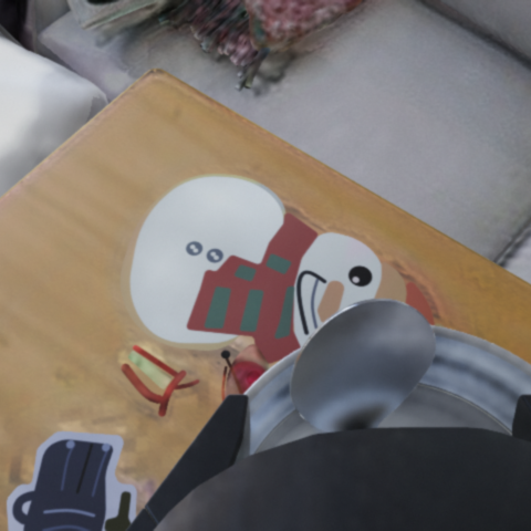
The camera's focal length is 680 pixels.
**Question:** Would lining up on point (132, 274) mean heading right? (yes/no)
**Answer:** No.

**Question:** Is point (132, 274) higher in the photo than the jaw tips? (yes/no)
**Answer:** Yes.

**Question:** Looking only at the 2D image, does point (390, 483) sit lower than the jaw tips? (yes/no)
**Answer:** Yes.

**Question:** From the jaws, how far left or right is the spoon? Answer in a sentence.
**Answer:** The left-right offset of the spoon with respect to the end effector is 3 mm to the left.

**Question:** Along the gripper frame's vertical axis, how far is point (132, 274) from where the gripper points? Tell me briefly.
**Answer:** It's 67 mm down.

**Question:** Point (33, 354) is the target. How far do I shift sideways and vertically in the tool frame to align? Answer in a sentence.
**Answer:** Move the gripper 127 mm to the left and 85 mm down.

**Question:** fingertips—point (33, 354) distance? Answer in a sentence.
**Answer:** The Euclidean distance from the gripper fingertips to point (33, 354) is 200 mm.

